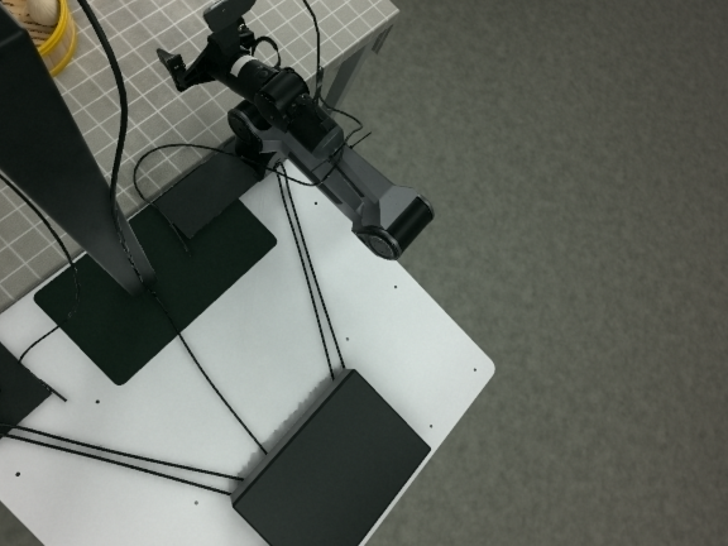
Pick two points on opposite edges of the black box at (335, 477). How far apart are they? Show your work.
Actual size ≈ 19.7 cm
Edges: (285, 433), (380, 518)
Size in the image = √((380 − 285)² + (518 − 433)²) = 127 px
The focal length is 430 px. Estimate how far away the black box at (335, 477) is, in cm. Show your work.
Depth = focal length × actual size / size in the image = 430 × 19.7 / 127 = 66.7 cm
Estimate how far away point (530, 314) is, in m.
1.75
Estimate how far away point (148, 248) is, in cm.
73.5
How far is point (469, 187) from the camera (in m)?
1.81
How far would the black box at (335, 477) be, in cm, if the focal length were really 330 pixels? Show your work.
Depth = focal length × actual size / size in the image = 330 × 19.7 / 127 = 51.2 cm
